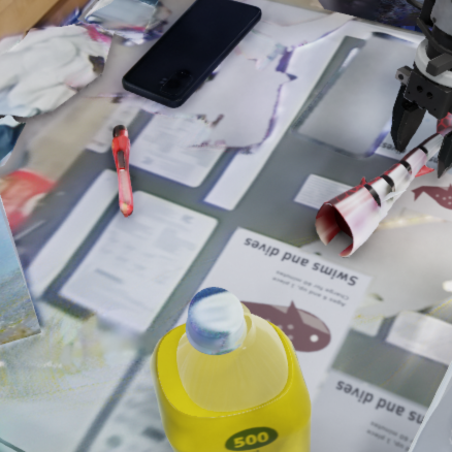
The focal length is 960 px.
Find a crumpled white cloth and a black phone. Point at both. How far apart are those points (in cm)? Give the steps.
Crumpled white cloth: pixel (52, 65), depth ≈ 101.6 cm
Black phone: pixel (204, 50), depth ≈ 101.3 cm
Difference in the image plane ≈ 16.2 cm
Depth difference = 101.6 - 101.3 = 0.3 cm
Total distance = sqrt(difference in the image plane^2 + depth difference^2) = sqrt(16.2^2 + 0.3^2) = 16.2 cm
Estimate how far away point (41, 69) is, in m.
1.011
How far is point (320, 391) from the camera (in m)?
0.734
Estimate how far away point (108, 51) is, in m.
1.058
